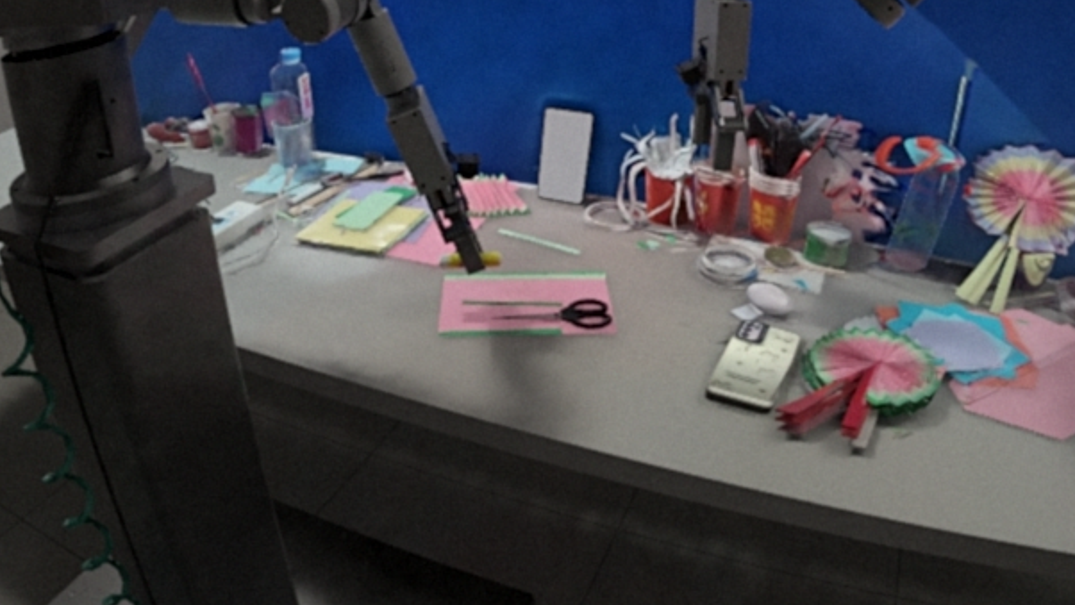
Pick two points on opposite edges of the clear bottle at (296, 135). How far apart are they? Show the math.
Actual size ≈ 20.1 cm
Endpoints: (288, 66), (302, 181)
Size in the image = √((302 − 288)² + (181 − 66)²) = 116 px
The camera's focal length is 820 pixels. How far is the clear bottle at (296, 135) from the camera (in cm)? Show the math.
Depth = focal length × actual size / size in the image = 820 × 20.1 / 116 = 142.1 cm
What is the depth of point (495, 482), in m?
1.764
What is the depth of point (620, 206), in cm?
122.6
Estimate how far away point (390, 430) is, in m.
1.939
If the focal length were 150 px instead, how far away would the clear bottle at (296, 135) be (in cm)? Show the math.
Depth = focal length × actual size / size in the image = 150 × 20.1 / 116 = 26.0 cm
